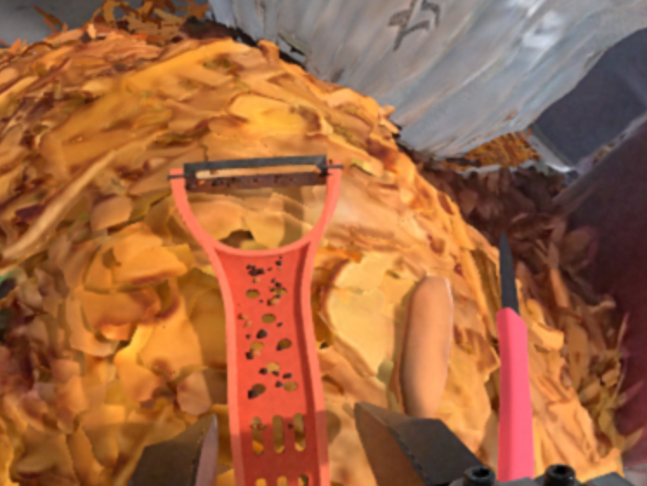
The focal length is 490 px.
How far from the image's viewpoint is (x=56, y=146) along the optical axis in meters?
0.18

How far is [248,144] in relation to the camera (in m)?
0.17

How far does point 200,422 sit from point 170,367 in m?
0.03

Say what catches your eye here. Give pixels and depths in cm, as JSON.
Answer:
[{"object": "small knife", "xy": [510, 434], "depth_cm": 15.8}, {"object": "red peeler", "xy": [273, 269], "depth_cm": 14.4}]

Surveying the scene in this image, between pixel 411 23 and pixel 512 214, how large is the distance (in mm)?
291

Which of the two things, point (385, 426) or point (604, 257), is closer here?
point (385, 426)

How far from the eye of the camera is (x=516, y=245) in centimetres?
55.1

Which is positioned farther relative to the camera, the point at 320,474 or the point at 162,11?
the point at 162,11

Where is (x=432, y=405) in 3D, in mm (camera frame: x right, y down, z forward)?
(35, 49, 144)

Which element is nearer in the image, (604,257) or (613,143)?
(604,257)

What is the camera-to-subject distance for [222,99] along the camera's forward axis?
0.19m

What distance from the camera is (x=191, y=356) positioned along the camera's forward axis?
0.454ft

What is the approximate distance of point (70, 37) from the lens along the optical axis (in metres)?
0.37

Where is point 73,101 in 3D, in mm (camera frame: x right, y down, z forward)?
(-115, -70, 206)

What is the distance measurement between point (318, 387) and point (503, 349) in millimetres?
94

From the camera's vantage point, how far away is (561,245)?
51.8cm

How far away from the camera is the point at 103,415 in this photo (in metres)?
0.14

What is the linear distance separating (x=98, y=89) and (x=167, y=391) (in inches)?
5.37
